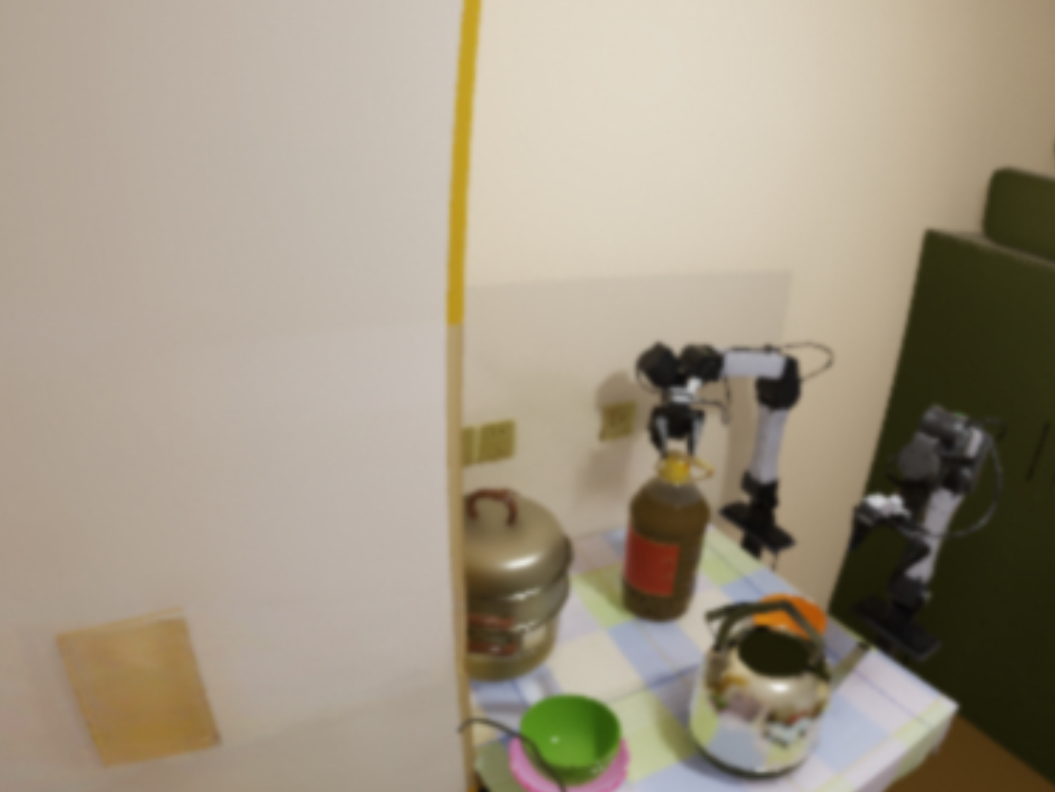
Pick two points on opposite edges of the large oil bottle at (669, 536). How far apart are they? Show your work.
Actual span ≈ 14.5 cm
Endpoints: (628, 531), (703, 541)
Apparent span = √((703 - 628)² + (541 - 531)²) = 76 px
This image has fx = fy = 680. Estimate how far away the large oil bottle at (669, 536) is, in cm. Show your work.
Depth = focal length · actual span / apparent span = 680 · 14.5 / 76 = 129.7 cm
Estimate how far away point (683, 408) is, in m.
1.26
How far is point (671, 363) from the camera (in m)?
1.33
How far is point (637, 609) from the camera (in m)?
1.31
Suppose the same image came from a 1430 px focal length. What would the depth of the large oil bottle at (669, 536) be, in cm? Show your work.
Depth = focal length · actual span / apparent span = 1430 · 14.5 / 76 = 272.8 cm
